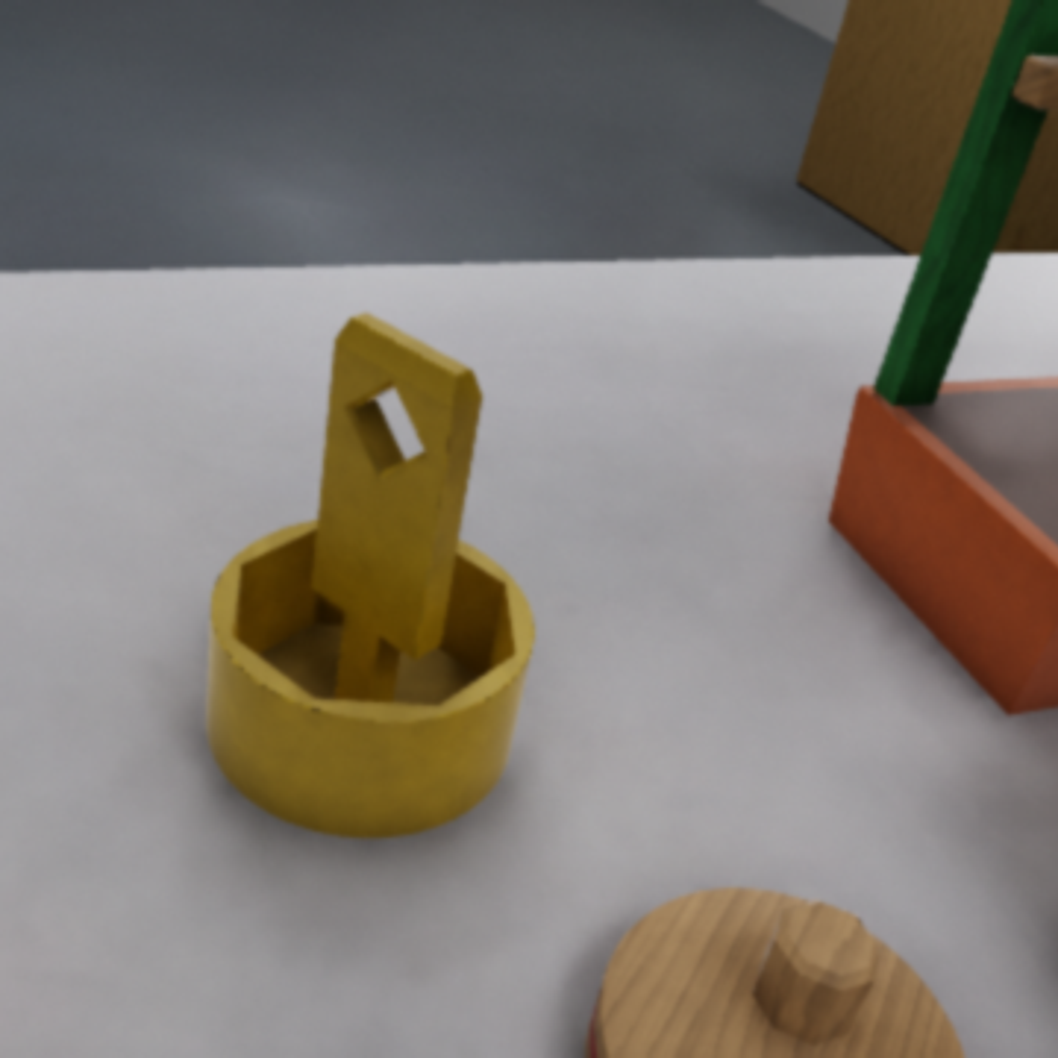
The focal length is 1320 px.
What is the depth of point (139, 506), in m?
0.342
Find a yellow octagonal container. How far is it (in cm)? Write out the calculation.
Pixel: (362, 606)
Opposite edges: (287, 822), (475, 441)
Apparent size = sqrt((475 - 287)**2 + (822 - 441)**2) = 425 px
True size ~ 8.5 cm
Depth = focal length * true size / apparent size = 1320 * 8.5 / 425 = 26.4 cm
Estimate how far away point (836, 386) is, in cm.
46.4
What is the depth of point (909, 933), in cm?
26.4
